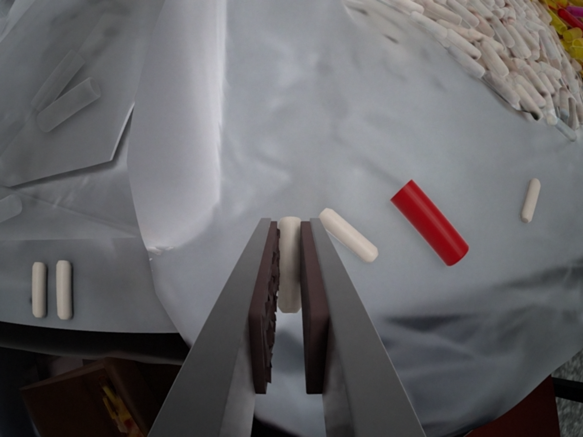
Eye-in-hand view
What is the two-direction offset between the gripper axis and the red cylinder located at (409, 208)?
Slide 5.5 cm to the right and 0.6 cm up.

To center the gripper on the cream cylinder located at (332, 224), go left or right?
Hmm, right.

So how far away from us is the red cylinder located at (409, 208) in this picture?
Looks like 12.8 cm.

